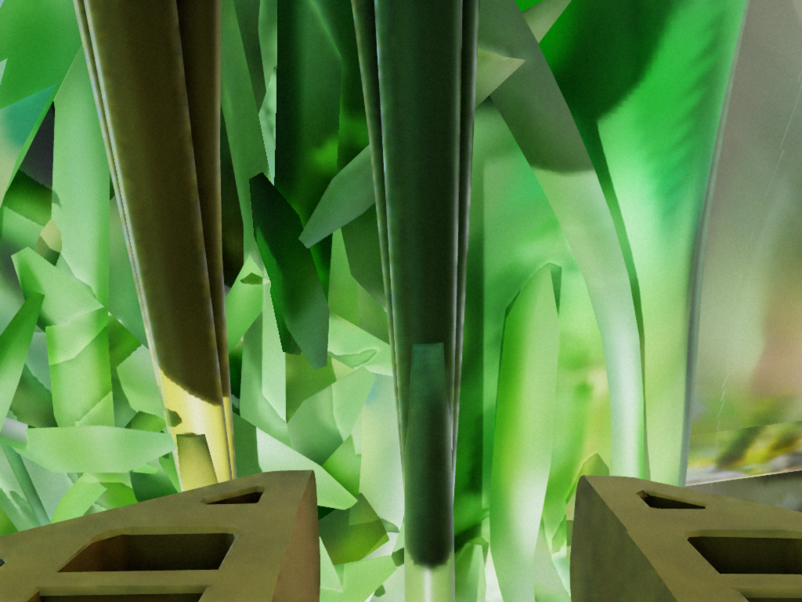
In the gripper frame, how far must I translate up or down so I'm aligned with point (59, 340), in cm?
up 1.5 centimeters
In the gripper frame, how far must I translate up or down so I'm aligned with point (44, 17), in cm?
up 5.0 centimeters
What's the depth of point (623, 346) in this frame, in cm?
15.2 centimeters
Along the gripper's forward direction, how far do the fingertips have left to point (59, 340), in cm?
1.5 centimeters
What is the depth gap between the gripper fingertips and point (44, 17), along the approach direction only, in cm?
1.2 centimeters
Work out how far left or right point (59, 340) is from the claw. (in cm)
left 4.3 centimeters
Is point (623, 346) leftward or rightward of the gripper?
right
